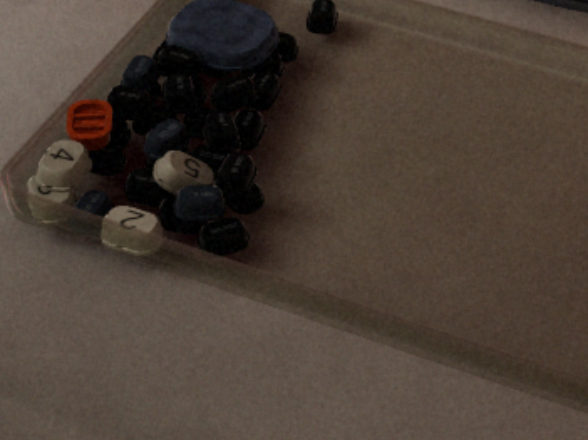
From the lens, the dark blue key at (x=166, y=136) is about 10 inches away.
Pixel (x=193, y=19) sits 11 inches from the camera.
The picture puts the small black key at (x=114, y=161) at a depth of 10 inches.
